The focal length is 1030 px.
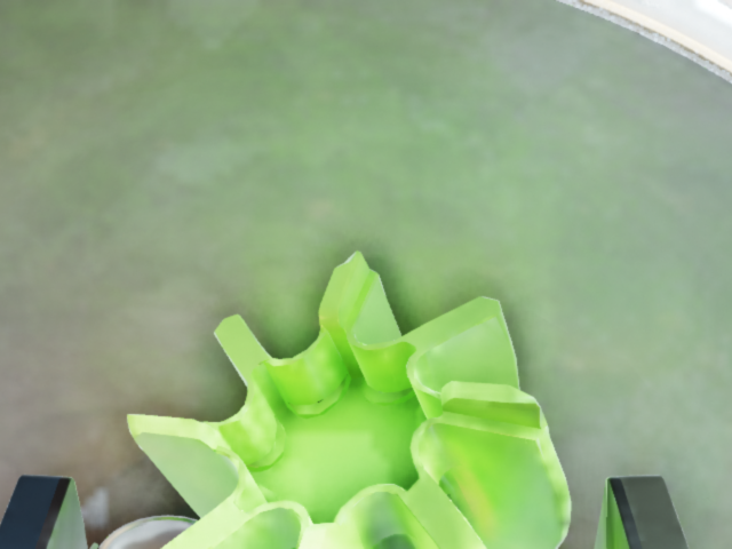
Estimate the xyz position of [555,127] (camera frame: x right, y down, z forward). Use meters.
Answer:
(0.024, -0.019, 0.134)

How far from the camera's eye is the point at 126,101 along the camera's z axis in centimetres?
13.0

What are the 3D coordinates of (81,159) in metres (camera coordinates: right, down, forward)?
(-0.038, -0.015, 0.137)

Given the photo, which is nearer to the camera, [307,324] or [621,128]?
[621,128]

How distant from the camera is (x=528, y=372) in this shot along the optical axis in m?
0.17

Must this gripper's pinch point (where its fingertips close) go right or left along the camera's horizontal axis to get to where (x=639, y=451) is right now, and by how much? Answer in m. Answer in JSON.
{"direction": "right", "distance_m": 0.047}

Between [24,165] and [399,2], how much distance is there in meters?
0.05

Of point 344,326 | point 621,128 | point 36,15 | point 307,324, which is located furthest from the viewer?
point 307,324

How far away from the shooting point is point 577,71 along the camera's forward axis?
0.12 metres

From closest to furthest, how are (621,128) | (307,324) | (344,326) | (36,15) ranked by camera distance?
1. (36,15)
2. (621,128)
3. (344,326)
4. (307,324)

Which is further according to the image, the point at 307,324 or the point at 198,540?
the point at 307,324

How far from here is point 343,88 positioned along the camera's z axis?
0.13 metres

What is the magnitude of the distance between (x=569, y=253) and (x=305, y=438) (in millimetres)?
48

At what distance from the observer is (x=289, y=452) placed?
0.15 metres

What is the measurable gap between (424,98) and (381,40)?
14 mm

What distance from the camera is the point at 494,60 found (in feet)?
0.41

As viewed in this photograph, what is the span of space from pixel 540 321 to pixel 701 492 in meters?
0.04

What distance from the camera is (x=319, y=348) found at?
0.15 meters

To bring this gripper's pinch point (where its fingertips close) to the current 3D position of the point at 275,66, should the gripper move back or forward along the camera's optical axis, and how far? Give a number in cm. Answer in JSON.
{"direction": "back", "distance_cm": 1.8}

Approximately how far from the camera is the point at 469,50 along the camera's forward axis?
123 mm

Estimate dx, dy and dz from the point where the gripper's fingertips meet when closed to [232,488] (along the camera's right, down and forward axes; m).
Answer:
(-0.016, 0.001, 0.001)

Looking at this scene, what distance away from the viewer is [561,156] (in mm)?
139

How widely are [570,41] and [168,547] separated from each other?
0.262 feet

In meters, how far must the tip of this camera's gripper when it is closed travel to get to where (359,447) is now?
0.006

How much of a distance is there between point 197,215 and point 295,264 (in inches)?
0.73

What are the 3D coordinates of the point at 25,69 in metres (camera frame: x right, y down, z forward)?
(-0.038, -0.023, 0.116)
